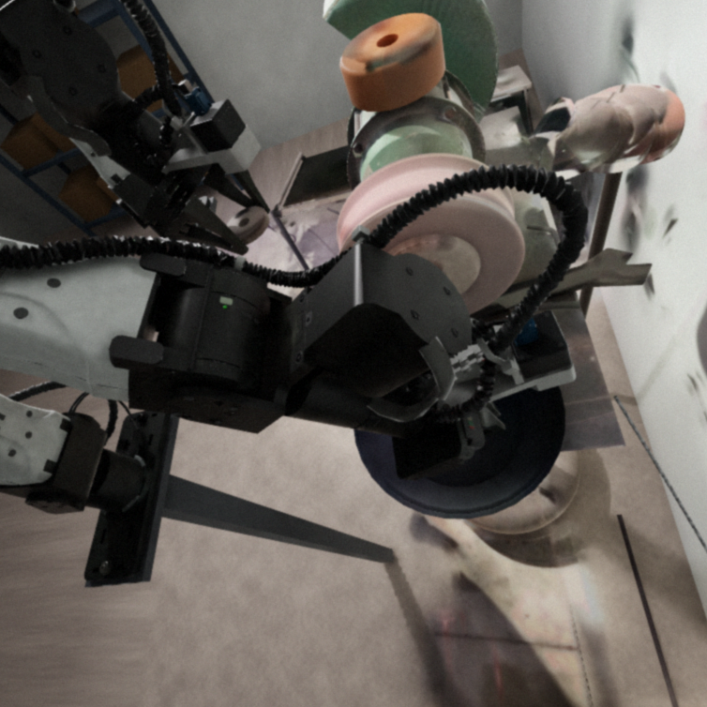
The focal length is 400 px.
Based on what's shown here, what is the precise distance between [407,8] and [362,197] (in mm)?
282

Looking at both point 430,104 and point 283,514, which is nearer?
point 430,104

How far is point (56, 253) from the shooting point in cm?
17.4

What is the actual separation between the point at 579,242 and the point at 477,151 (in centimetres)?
28.2

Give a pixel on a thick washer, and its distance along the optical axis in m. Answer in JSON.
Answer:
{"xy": [249, 229], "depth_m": 0.432}

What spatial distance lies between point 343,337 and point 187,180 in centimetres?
28.8

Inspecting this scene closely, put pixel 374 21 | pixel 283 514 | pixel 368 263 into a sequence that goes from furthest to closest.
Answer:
pixel 283 514 → pixel 374 21 → pixel 368 263

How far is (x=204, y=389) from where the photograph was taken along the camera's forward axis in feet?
0.64

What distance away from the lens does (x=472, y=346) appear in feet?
0.92

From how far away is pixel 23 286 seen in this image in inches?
6.74

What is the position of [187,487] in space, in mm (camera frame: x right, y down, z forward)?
(-231, 186, 559)

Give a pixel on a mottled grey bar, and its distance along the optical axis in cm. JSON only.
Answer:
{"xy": [606, 273], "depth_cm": 42.8}

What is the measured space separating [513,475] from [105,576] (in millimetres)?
445

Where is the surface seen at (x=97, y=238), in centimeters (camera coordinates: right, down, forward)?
(-11.9, -5.3, 18.7)

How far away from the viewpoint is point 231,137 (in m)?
0.33

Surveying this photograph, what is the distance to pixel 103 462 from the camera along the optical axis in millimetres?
447

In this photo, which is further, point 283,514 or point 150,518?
point 283,514

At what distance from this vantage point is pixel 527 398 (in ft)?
1.25

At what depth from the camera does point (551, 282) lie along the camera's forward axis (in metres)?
0.19
